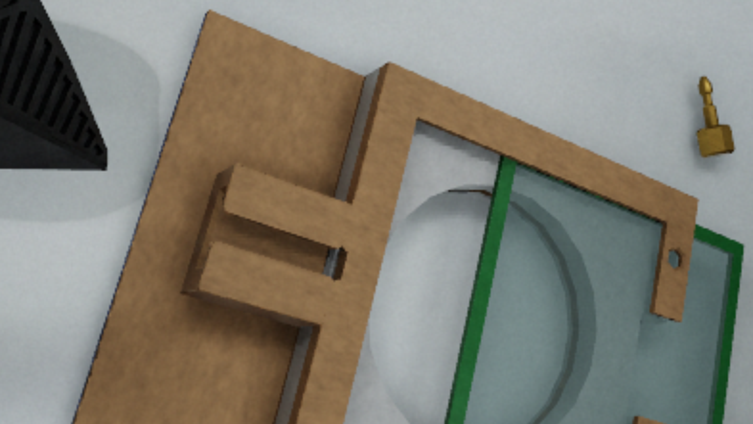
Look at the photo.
Whether the pane at (533,367) is to the gripper's right.
Answer: Yes
left/right + up/down from the gripper's centerline to the wooden-framed board at (274,194)
In inches, please. Answer in a sentence.
Answer: Move 1.1 inches to the right and 1.8 inches up to align with the wooden-framed board at (274,194).
Am I to the right of the brass-gold peg at (719,139), meaning I should slide left?
Answer: No
What do the fingertips have to move, sideways, up/down and forward/back, to reach pixel (209,206)? In inches, please. Reply in plain English.
Answer: About 0.3 inches to the right, 1.7 inches up and 3.5 inches forward.
Up or down relative to the camera picture to get the arm pointing at pixel (593,185)? Tell me briefly.
Answer: Up.
The gripper needs to line up with pixel (593,185); what side-to-side move does that take? In inches, please. Tell me briefly.
Answer: Estimate: 5.3 inches to the right.
What move do the gripper fingers need, in their own frame, to reach pixel (470,162)? In inches, please. Answer in a sentence.
Answer: The fingertips need to go 3.5 inches to the right, 2.6 inches up and 5.1 inches forward.
